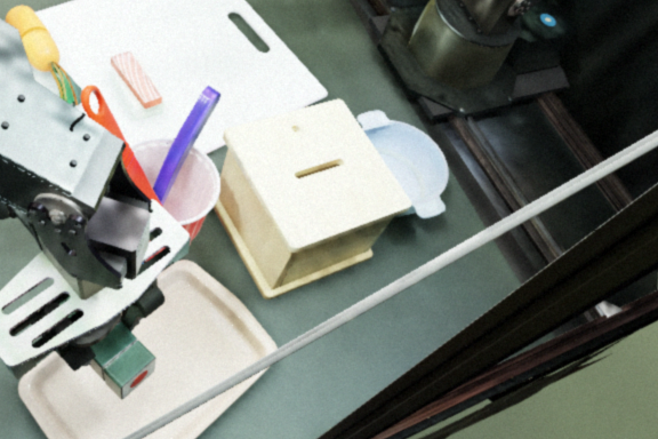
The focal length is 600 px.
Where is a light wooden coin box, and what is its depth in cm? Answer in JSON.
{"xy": [295, 184], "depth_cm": 59.2}
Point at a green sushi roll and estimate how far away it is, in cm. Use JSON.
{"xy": [126, 368], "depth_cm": 47.6}
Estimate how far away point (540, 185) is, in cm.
83.2
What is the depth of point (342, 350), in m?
0.652
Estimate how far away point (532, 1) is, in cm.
73.7
